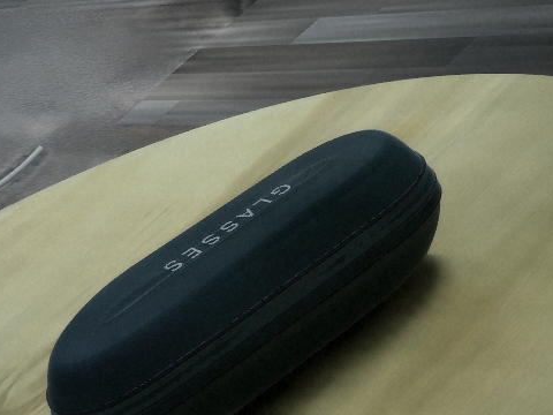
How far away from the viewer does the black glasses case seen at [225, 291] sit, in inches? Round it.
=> 28 inches.
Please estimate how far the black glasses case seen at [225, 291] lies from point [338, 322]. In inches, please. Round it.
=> 2 inches.
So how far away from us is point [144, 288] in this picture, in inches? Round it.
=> 29 inches.
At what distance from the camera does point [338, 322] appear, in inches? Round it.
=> 29 inches.
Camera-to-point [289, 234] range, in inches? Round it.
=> 28 inches.
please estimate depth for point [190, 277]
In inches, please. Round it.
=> 28 inches.
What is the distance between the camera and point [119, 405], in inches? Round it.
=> 28 inches.
